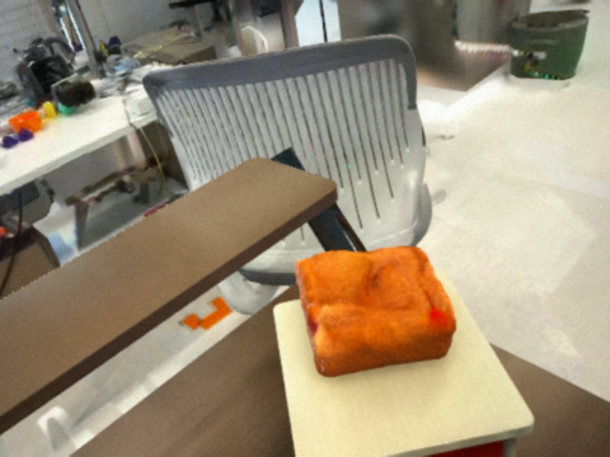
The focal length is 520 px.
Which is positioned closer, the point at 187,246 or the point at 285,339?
the point at 285,339

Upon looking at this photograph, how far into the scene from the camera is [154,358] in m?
1.50

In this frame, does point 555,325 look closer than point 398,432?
No

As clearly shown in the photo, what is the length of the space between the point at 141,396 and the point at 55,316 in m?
1.05

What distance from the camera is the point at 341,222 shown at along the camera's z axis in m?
0.59

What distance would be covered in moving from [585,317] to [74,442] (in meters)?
1.39

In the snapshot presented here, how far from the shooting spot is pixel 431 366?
36.1 cm

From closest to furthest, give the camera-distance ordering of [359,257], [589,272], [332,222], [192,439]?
[359,257] < [192,439] < [332,222] < [589,272]

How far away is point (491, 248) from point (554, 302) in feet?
0.93

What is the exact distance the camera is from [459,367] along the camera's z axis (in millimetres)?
357

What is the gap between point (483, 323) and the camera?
1456 millimetres

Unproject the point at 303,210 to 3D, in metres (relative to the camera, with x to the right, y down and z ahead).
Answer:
(-0.002, -0.019, 0.517)

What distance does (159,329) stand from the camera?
5.240ft

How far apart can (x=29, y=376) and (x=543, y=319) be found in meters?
1.37

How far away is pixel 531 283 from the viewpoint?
1556mm

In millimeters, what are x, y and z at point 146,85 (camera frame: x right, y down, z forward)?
(-253, -228, 807)

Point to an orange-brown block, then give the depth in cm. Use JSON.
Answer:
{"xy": [406, 305], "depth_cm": 34.5}

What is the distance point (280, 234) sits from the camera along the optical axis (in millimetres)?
502
